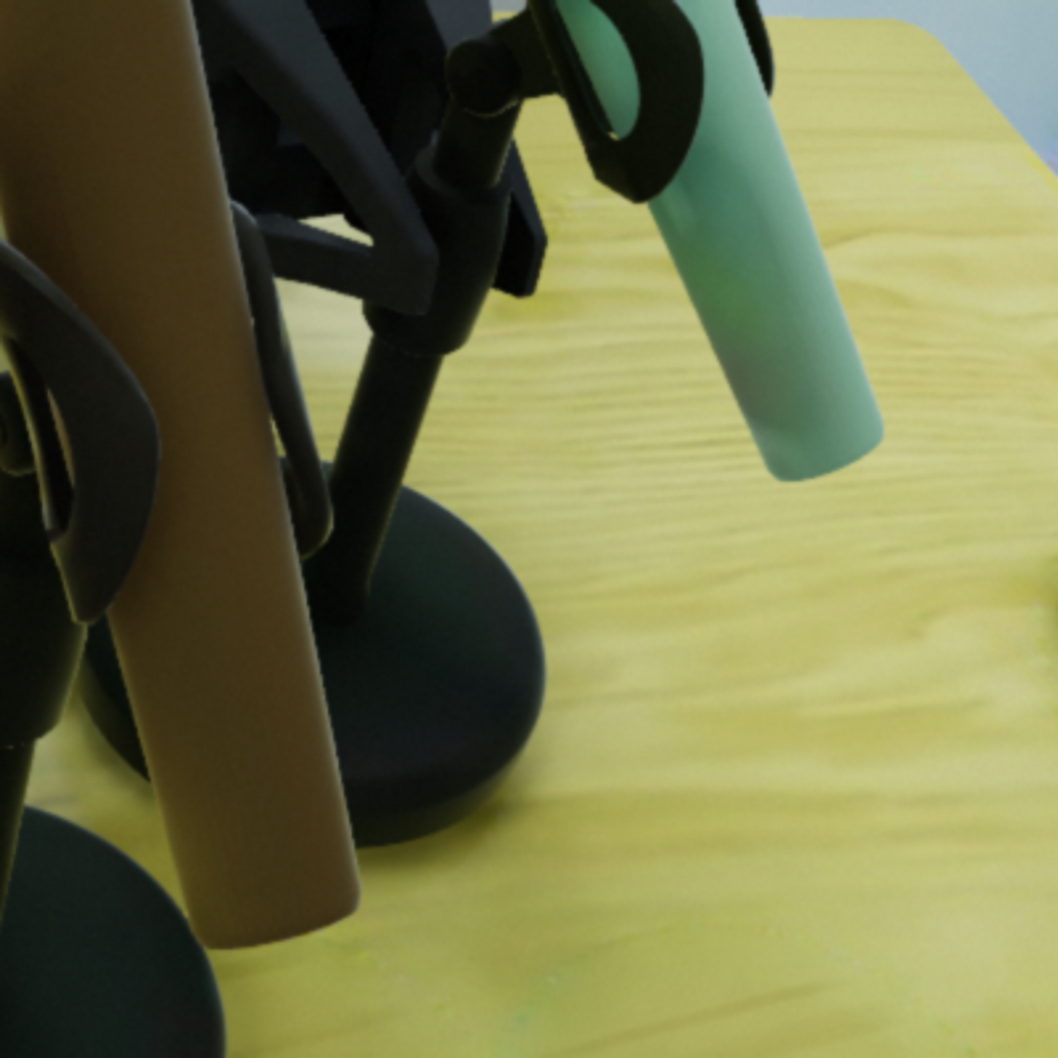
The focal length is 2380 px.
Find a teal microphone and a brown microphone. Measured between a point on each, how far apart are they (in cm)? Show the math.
Teal microphone: at (739, 300), depth ≈ 42.8 cm
Brown microphone: at (255, 733), depth ≈ 31.2 cm
Difference across the image ≈ 9.8 cm
Depth difference = 42.8 - 31.2 = 11.6 cm
Total distance = sqrt(difference across the image^2 + depth difference^2) = sqrt(9.8^2 + 11.6^2) = 15.2 cm
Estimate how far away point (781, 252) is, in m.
0.426
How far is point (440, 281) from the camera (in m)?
0.466
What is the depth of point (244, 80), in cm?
47.8
